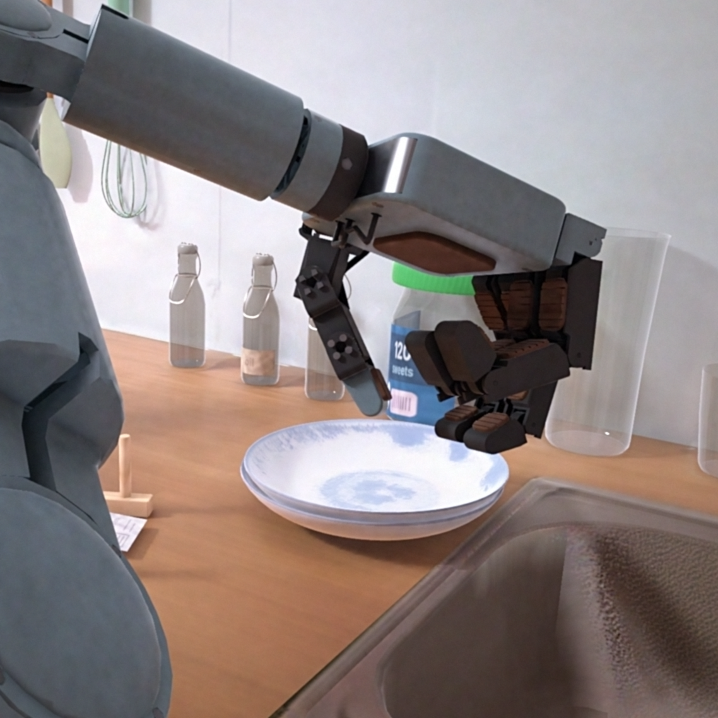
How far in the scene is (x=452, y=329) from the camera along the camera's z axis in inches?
14.85

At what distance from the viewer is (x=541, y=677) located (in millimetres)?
713

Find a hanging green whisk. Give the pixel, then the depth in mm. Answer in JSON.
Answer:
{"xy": [118, 148], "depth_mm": 1151}

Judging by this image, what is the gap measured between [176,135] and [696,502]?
1.897 feet

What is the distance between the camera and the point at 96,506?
22.9 centimetres

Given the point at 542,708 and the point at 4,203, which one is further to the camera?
the point at 542,708

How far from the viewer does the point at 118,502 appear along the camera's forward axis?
651mm

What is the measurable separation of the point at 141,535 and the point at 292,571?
0.120 metres

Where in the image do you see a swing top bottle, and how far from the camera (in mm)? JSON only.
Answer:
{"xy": [258, 364], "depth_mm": 1014}

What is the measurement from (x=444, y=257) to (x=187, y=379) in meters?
0.674

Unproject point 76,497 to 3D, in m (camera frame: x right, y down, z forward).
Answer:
(-0.073, 0.036, 0.223)

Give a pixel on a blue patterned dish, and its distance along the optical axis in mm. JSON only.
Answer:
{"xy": [431, 525], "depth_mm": 593}

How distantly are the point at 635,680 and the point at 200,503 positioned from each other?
38.0cm

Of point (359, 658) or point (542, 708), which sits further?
point (542, 708)

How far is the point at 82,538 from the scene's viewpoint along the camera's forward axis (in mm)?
206

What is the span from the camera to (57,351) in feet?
0.723

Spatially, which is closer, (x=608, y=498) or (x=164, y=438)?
(x=608, y=498)

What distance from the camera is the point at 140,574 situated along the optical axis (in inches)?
22.42

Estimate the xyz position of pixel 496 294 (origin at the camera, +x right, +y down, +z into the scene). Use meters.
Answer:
(0.075, -0.035, 0.470)

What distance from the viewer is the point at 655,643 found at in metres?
0.691
